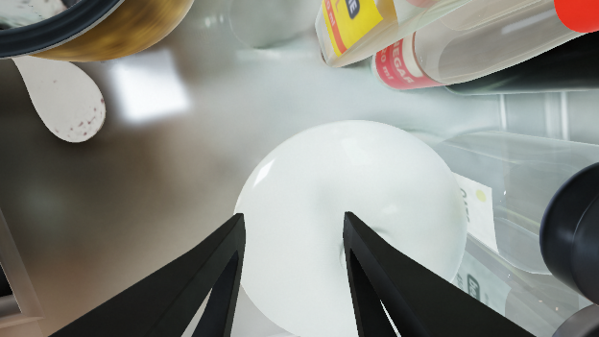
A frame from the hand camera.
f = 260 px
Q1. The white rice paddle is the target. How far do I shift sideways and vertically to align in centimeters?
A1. left: 22.6 cm, up: 1.4 cm

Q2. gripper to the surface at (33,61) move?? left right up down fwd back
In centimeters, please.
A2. left: 26.6 cm, up: 4.2 cm, forward: 18.8 cm

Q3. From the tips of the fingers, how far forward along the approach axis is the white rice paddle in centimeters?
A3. about 17.9 cm

